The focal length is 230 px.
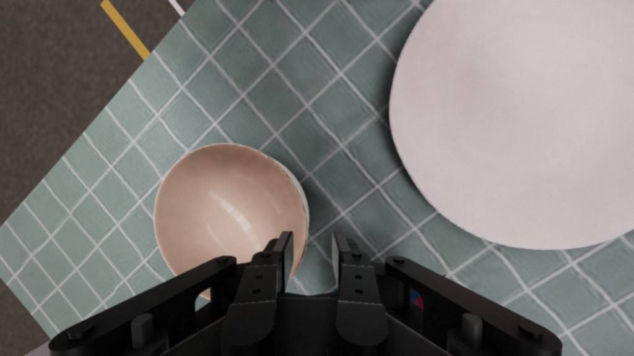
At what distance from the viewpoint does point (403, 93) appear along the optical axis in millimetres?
168

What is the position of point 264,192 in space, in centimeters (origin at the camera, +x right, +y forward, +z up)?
(-4.8, 21.1, -1.3)

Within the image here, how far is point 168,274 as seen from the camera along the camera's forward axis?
24.1cm

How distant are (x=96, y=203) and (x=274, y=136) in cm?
21.0

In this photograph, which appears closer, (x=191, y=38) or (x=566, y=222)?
(x=566, y=222)

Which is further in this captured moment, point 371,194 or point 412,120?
point 371,194

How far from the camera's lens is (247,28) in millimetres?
207

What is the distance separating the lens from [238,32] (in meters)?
0.209

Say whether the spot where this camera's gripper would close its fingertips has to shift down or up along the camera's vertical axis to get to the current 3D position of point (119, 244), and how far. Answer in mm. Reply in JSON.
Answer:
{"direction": "down", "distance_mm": 25}

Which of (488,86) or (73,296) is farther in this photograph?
(73,296)

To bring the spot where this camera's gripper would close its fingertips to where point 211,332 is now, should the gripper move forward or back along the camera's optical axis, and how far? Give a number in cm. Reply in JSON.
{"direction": "back", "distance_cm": 8.6}

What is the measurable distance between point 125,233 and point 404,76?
306 mm

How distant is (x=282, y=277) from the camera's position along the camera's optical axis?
119 mm

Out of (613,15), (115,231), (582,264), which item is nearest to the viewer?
(613,15)

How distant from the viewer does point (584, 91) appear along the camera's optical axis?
0.168 m

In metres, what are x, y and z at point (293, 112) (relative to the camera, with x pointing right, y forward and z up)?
(-0.021, 0.207, 0.058)

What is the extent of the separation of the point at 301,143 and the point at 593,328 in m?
0.280

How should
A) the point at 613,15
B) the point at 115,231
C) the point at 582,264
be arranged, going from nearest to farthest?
the point at 613,15 → the point at 582,264 → the point at 115,231

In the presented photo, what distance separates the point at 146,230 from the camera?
241 millimetres

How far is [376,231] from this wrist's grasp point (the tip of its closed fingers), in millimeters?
79

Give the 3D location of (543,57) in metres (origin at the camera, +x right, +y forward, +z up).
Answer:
(0.166, 0.171, 0.089)

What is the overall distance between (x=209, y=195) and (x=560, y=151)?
11.10 inches

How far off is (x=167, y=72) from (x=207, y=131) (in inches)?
2.70

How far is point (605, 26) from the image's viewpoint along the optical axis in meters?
0.160

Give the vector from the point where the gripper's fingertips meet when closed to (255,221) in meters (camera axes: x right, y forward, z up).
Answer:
(-0.055, 0.068, 0.005)

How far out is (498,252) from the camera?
0.191 metres

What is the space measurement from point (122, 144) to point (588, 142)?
40.4 cm
